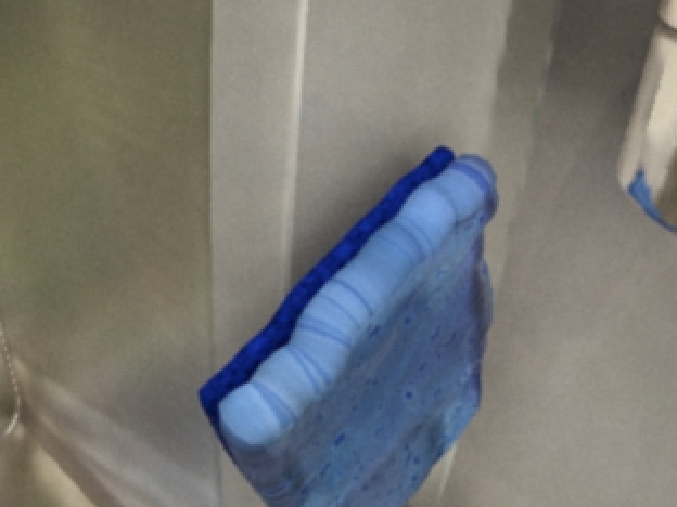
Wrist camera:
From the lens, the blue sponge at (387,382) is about 14 centimetres away.
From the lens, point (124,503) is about 25 centimetres away.
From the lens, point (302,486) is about 13 centimetres away.
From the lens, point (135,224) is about 16 centimetres away.
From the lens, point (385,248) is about 11 centimetres away.
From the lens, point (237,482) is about 16 centimetres away.
